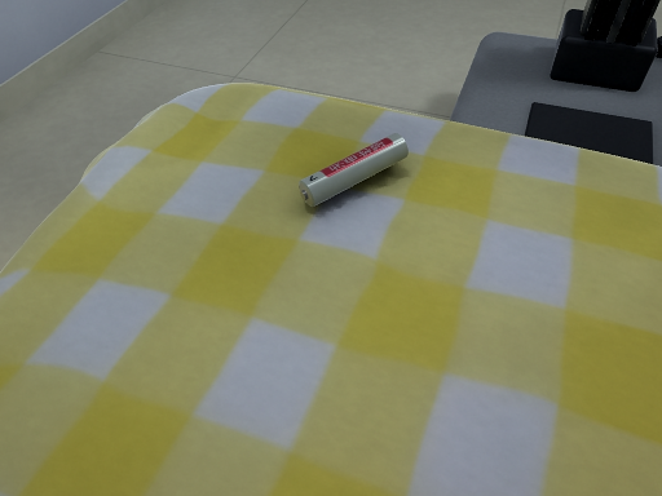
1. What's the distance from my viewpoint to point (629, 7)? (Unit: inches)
Its depth is about 32.7 inches.
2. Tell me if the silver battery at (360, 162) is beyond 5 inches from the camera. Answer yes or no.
Yes
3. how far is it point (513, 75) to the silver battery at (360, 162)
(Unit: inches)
Roughly 36.2 inches in a straight line.
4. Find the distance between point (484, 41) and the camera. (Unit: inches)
It's 42.5 inches away.
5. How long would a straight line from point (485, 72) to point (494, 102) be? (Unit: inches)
roughly 4.0 inches
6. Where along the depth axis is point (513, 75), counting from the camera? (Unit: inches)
Maybe 38.2 inches.
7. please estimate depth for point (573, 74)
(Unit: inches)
36.6 inches from the camera.
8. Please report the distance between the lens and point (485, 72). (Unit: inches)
Somewhere near 38.7 inches.
